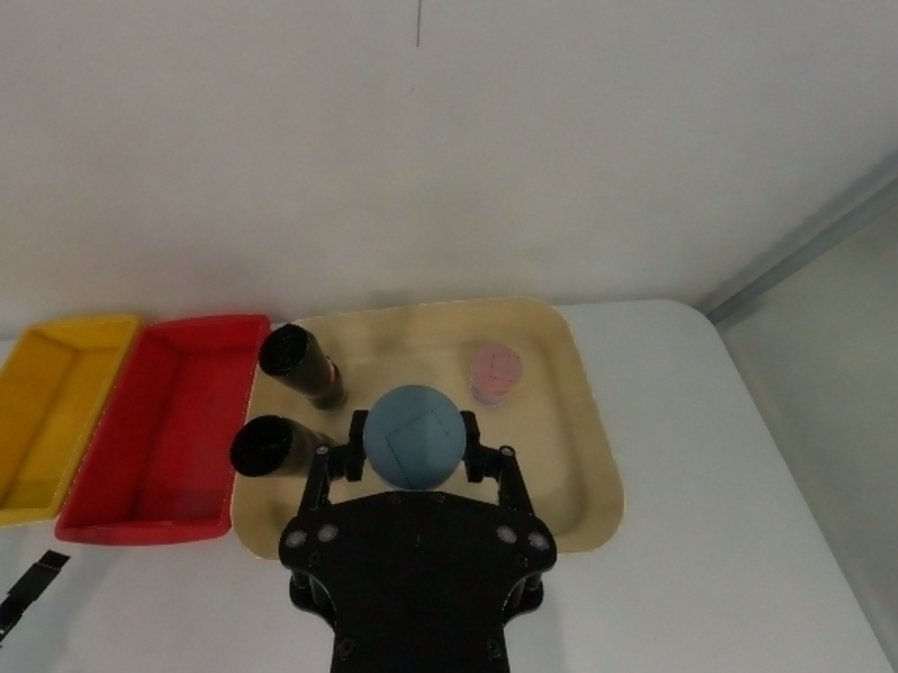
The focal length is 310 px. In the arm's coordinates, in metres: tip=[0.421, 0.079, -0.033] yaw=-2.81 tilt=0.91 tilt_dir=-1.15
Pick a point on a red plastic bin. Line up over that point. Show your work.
Red plastic bin: pixel (143, 485)
Spot straight below the gripper: (417, 434)
Offset right in the image ≈ -0.358 m
Offset up in the image ≈ -0.026 m
Image right, in the arm's axes = (cos(yaw), sin(yaw)) = (cos(-2.81), sin(-2.81)) = (-0.946, -0.326)
Image up, in the arm's axes = (-sin(yaw), cos(yaw)) = (0.326, -0.946)
Move = offset right × image right + offset up × image up = -0.358 × (-0.946, -0.326) + (-0.026) × (0.326, -0.946) = (0.330, 0.141) m
Goal = tip + move = (0.421, 0.079) + (0.330, 0.141) = (0.751, 0.220) m
Length of the move = √(0.330² + 0.141²) = 0.359 m
Lined up before the move (within 0.02 m)? 0.359 ≥ 0.02, so no
